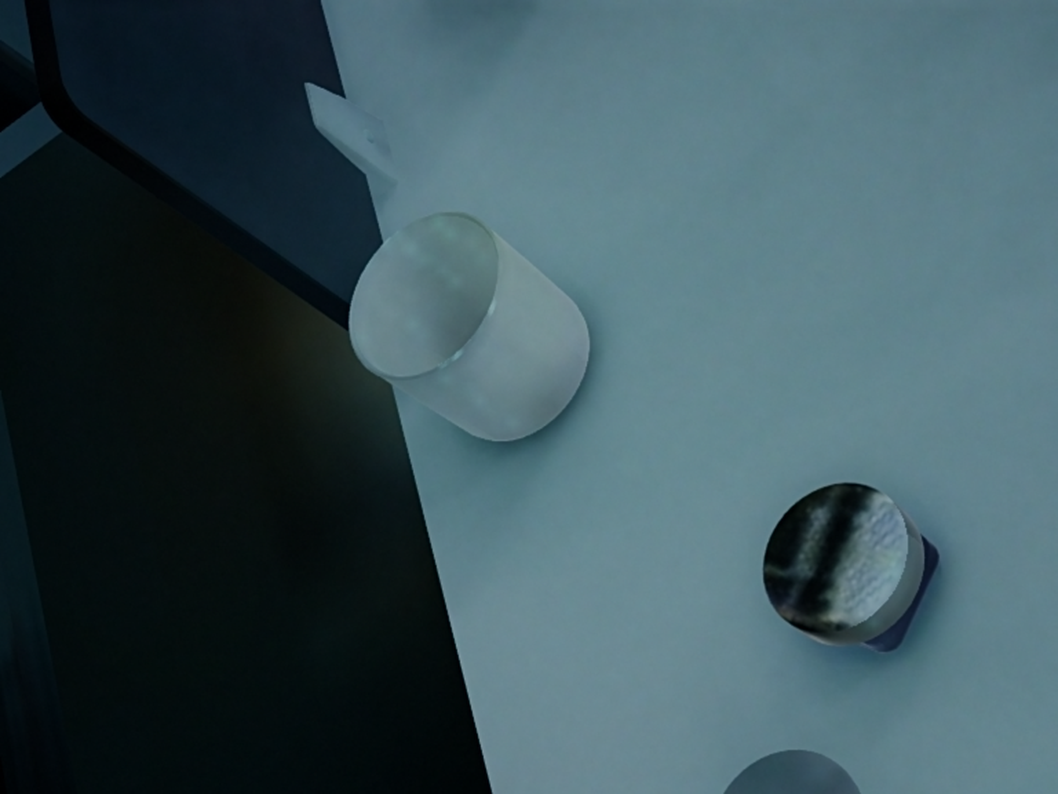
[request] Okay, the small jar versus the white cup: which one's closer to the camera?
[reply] That would be the small jar.
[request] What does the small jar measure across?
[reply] Something like 6.3 cm.
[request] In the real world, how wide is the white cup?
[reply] Somewhere near 10.7 cm.
